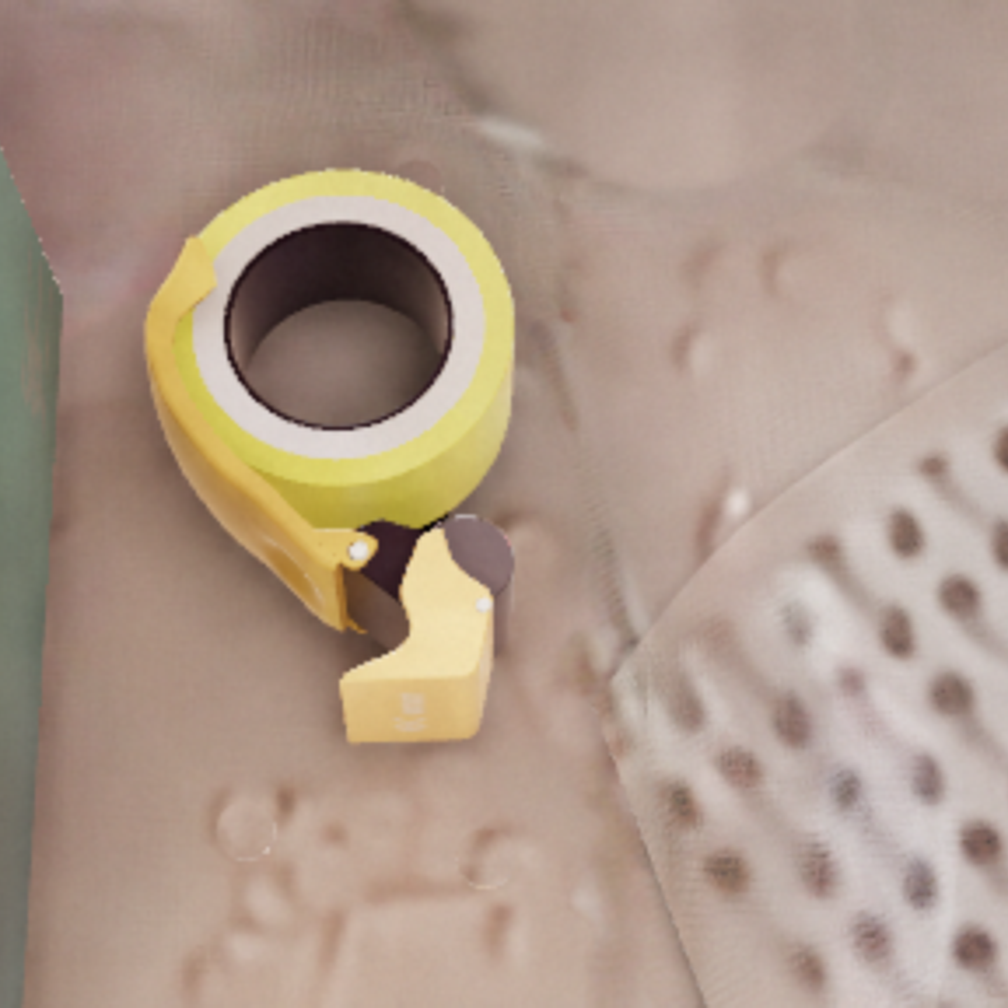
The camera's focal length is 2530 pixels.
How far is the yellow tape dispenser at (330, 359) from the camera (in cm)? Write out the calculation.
Physical size ≈ 14.2 cm
Edge pixels: (330, 172), (330, 626)
Size in the image = 626 − 172 = 454 px
Depth = focal length × physical size / size in the image = 2530 × 14.2 / 454 = 79.1 cm
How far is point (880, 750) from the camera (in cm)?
76.8
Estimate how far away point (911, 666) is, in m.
0.776
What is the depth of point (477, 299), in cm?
77.3
